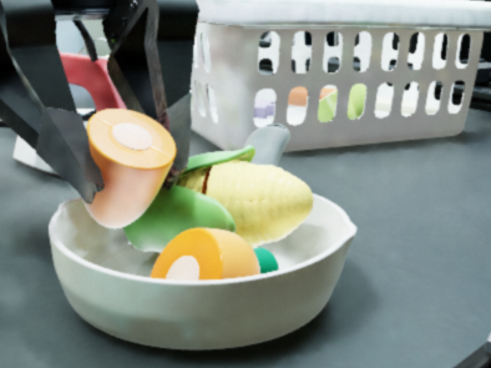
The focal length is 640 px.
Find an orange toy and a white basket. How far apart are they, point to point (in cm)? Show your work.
Orange toy: at (132, 152), depth ≈ 22.9 cm
White basket: at (355, 13), depth ≈ 41.0 cm
Gap across the image ≈ 16.2 cm
Depth gap = 41.0 - 22.9 = 18.1 cm
Distance = √(gap across the image² + depth gap²) = √(16.2² + 18.1²) = 24.3 cm
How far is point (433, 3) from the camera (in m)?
0.435
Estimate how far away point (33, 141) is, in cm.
23.9
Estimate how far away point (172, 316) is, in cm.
19.8
